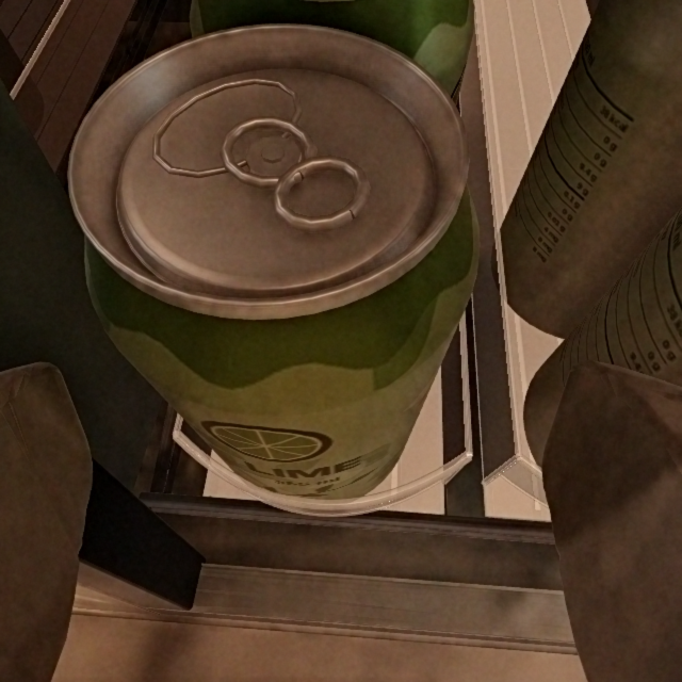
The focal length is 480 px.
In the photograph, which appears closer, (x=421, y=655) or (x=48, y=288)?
(x=48, y=288)

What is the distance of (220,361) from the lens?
0.201ft

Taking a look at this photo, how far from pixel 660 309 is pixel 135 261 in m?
0.09

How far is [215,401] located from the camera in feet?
0.22

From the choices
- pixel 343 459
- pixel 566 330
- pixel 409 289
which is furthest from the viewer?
pixel 566 330

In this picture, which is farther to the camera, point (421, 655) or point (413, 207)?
point (421, 655)

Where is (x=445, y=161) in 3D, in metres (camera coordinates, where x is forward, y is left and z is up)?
(0.069, -0.015, 0.026)

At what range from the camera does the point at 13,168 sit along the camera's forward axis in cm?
10.4

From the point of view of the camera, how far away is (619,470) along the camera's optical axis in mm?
61

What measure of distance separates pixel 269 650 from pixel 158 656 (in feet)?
0.18

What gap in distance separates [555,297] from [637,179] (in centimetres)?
5.3

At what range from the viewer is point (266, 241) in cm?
6.2

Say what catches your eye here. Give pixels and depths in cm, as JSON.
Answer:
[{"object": "green can", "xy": [201, 221], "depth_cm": 6.4}]

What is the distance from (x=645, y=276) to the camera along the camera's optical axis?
0.325ft

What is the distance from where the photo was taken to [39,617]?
0.205ft

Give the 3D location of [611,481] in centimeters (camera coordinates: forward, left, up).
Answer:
(6.3, -3.6, -1.9)

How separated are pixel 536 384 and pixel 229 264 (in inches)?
5.02

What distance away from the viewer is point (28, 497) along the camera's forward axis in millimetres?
64
